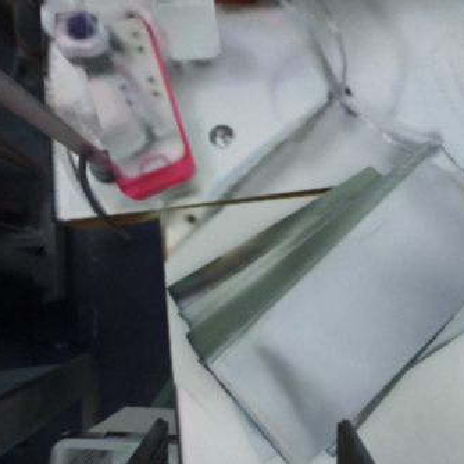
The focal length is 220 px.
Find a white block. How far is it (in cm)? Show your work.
Pixel: (197, 31)
Edge pixels: (159, 25), (216, 20)
Span in the image = sqrt((216 - 159)^2 + (25 - 20)^2) = 57 px
True span: about 5.1 cm
Depth = focal length * true span / span in the image = 220 * 5.1 / 57 = 19.7 cm
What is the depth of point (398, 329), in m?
0.200
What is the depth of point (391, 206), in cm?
20.8
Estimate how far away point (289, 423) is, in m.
0.193
